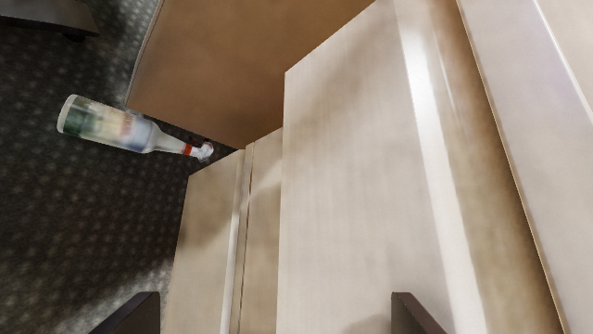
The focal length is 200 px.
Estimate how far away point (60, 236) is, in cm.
41.3
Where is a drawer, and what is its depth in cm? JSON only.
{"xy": [208, 224], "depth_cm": 37.7}
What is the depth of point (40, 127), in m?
0.423
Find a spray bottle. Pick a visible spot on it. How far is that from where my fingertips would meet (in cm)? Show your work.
Where the fingertips would meet: pixel (278, 292), depth: about 8.9 cm
Spray bottle: pixel (129, 132), depth: about 46.1 cm
Forward = object depth - fingertip depth = 46.1 - 8.9 = 37.2 cm
Right of the fingertips: about -37.1 cm
Down from the fingertips: about -13.4 cm
Total distance = sqrt(forward^2 + right^2 + down^2) = sqrt(37.2^2 + (-37.1)^2 + (-13.4)^2) = 54.2 cm
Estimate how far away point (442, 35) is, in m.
0.105
